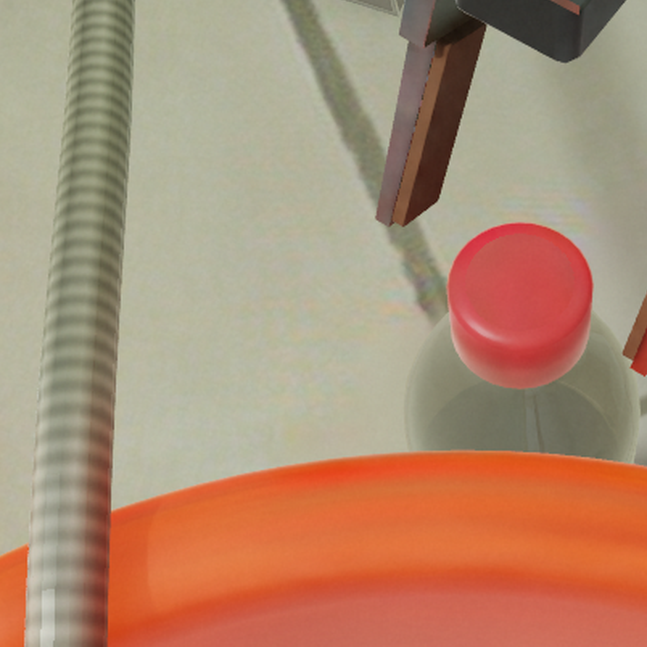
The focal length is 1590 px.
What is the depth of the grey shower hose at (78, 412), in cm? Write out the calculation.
Physical size ≈ 1.2 cm
Opposite edges: (37, 411), (114, 413)
Size in the image = √((114 - 37)² + (413 - 411)²) = 77 px
Distance = focal length × physical size / size in the image = 1590 × 1.2 / 77 = 24.8 cm
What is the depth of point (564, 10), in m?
0.247
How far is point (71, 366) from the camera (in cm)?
25.8
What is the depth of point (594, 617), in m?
0.264
